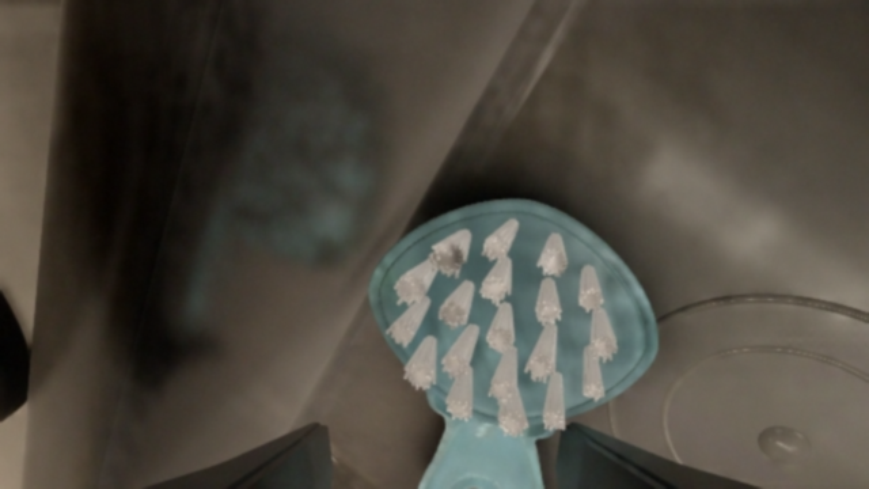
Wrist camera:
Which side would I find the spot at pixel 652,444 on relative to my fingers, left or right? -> Right!
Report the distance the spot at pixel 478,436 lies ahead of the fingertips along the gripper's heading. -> Something like 1.7 cm.
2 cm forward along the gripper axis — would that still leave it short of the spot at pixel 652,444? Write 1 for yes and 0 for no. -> 0
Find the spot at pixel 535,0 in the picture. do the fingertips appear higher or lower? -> The fingertips are lower in the picture.
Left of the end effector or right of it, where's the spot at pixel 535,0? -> right
